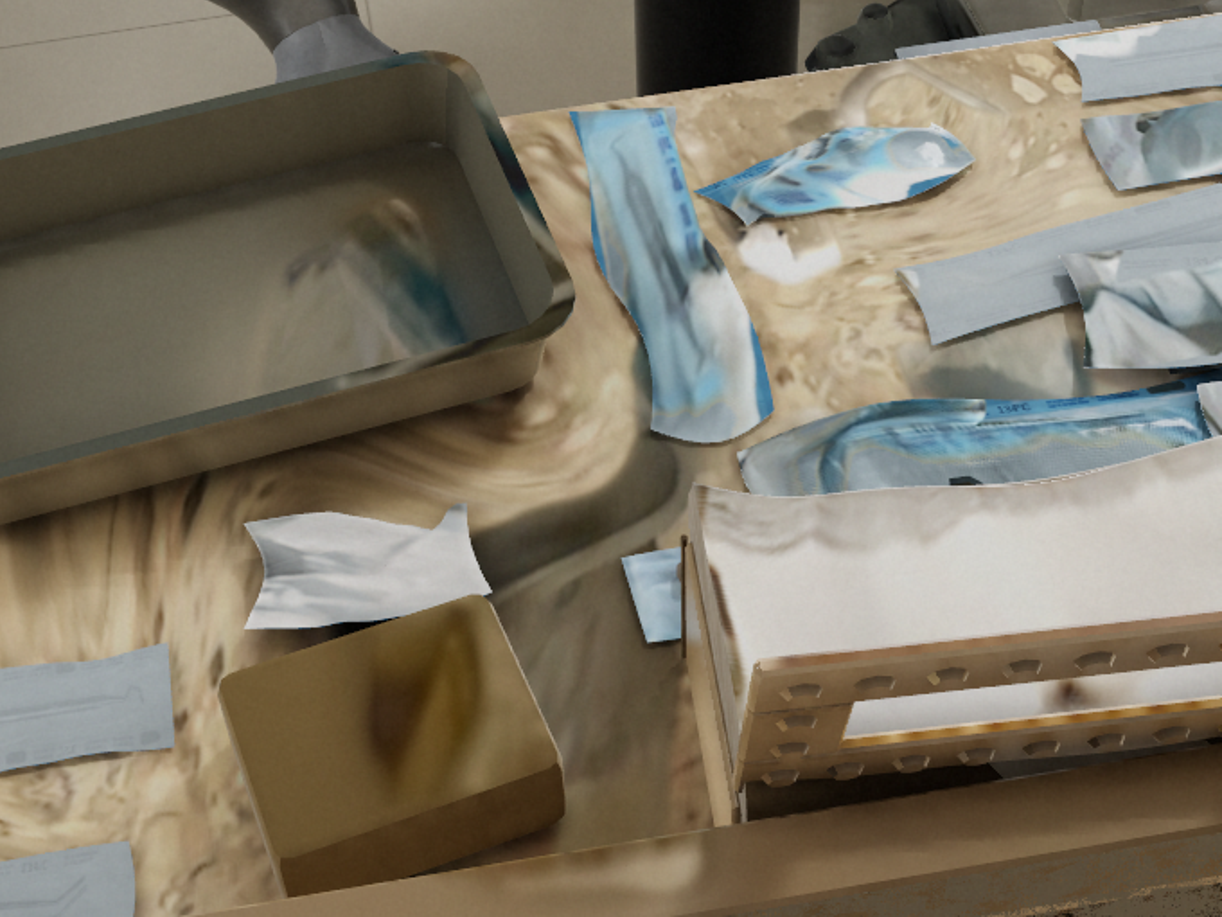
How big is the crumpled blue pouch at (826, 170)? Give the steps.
True size ≈ 14.5 cm
Edges: (693, 191), (968, 149)
Size in the image = √((968 − 693)² + (191 − 149)²) = 278 px
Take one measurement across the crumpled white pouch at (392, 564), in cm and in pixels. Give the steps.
True size ≈ 9.2 cm
Edges: (264, 573), (475, 559)
Size in the image = √((475 − 264)² + (573 − 559)²) = 211 px
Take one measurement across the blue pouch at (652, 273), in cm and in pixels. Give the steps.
True size ≈ 5.8 cm
Edges: (611, 287), (718, 253)
Size in the image = √((718 − 611)² + (287 − 253)²) = 112 px
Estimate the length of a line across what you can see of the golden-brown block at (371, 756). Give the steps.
True size ≈ 11.7 cm
Edges: (248, 797), (536, 703)
Size in the image = √((536 − 248)² + (797 − 703)²) = 303 px
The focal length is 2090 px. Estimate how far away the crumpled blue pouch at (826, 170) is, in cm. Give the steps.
Depth = focal length × true size / size in the image = 2090 × 14.5 / 278 = 109.0 cm
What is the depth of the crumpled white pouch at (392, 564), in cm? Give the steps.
Depth = focal length × true size / size in the image = 2090 × 9.2 / 211 = 91.1 cm
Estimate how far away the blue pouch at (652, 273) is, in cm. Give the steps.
Depth = focal length × true size / size in the image = 2090 × 5.8 / 112 = 108.2 cm
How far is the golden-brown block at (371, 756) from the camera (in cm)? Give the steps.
Depth = focal length × true size / size in the image = 2090 × 11.7 / 303 = 80.7 cm
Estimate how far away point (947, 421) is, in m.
0.96
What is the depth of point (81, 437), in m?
0.98
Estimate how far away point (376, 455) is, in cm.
96.9
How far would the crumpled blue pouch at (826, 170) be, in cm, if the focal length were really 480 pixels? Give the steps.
Depth = focal length × true size / size in the image = 480 × 14.5 / 278 = 25.0 cm
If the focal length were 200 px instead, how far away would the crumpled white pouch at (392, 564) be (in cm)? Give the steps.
Depth = focal length × true size / size in the image = 200 × 9.2 / 211 = 8.7 cm
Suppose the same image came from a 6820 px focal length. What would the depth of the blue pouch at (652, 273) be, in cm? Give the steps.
Depth = focal length × true size / size in the image = 6820 × 5.8 / 112 = 353.2 cm
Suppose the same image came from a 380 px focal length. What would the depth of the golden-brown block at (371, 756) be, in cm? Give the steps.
Depth = focal length × true size / size in the image = 380 × 11.7 / 303 = 14.7 cm
